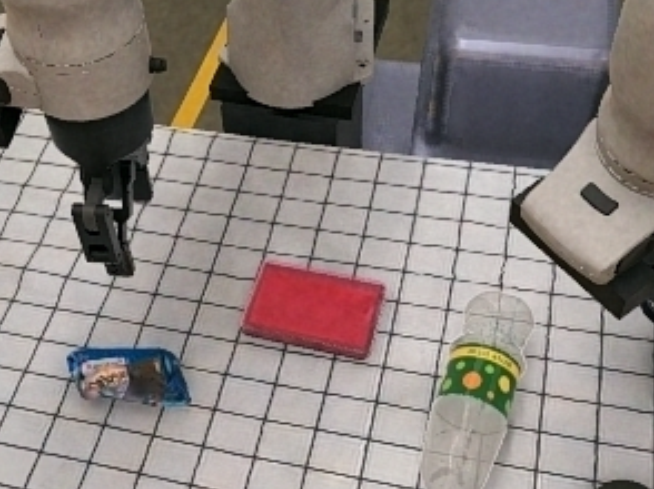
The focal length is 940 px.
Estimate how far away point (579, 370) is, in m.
0.853
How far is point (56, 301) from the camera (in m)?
0.945
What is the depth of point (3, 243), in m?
0.997
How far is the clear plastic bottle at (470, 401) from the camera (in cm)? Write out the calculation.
Actual span ≈ 6.0 cm
Edges: (438, 391), (509, 413)
Span in the image = √((509 − 438)² + (413 − 391)²) = 74 px
Distance = focal length × actual span ÷ span in the image = 940 × 6.0 ÷ 74 = 76.2 cm
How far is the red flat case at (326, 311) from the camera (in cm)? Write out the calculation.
Actual span ≈ 12.4 cm
Edges: (251, 295), (377, 322)
Span in the image = √((377 − 251)² + (322 − 295)²) = 129 px
Distance = focal length × actual span ÷ span in the image = 940 × 12.4 ÷ 129 = 90.4 cm
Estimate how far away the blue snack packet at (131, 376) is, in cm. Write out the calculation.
Actual span ≈ 10.1 cm
Edges: (73, 376), (184, 376)
Span in the image = 184 − 73 = 111 px
Distance = focal length × actual span ÷ span in the image = 940 × 10.1 ÷ 111 = 85.5 cm
